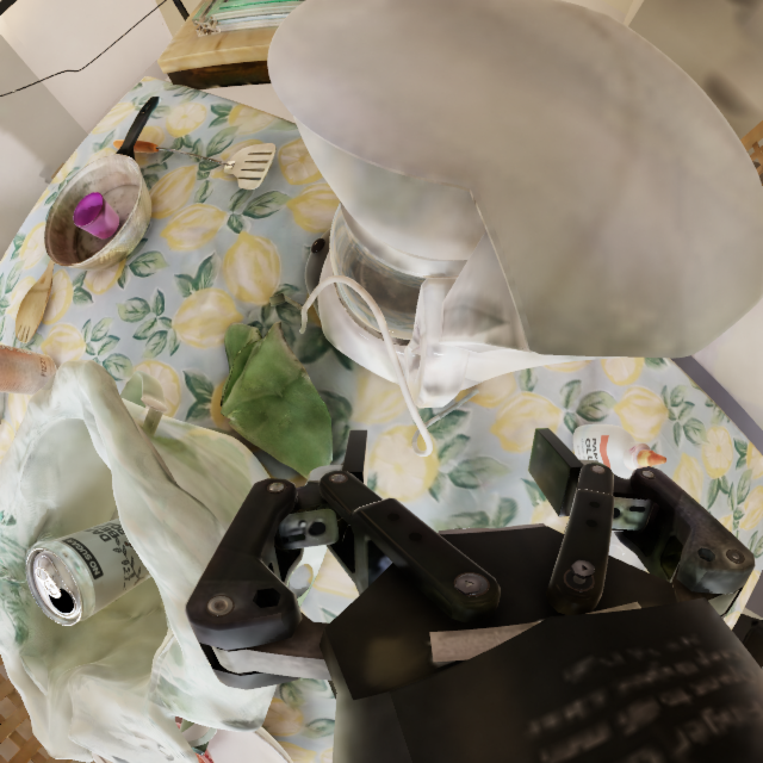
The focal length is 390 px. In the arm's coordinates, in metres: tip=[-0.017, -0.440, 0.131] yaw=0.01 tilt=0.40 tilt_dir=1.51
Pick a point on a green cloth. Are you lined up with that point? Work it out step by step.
Green cloth: at (296, 435)
Going straight down, the gripper lands at: (405, 432)
Offset right in the image ≈ -0.107 m
Offset up in the image ≈ -0.005 m
Image right, in the arm's axes = (cos(yaw), sin(yaw)) = (cos(0.01), sin(0.01)) = (1.000, 0.010)
Image up, in the arm's axes = (-sin(yaw), cos(yaw)) = (-0.010, 1.000)
Move = offset right × image right + offset up × image up = -0.107 × (1.000, 0.010) + (-0.005) × (-0.010, 1.000) = (-0.107, -0.006) m
New position = tip + move = (-0.017, -0.440) + (-0.107, -0.006) = (-0.124, -0.446) m
Distance to move = √((-0.107)² + (-0.006)²) = 0.107 m
Lined up (within 0.02 m)? 0.107 ≥ 0.02, so no
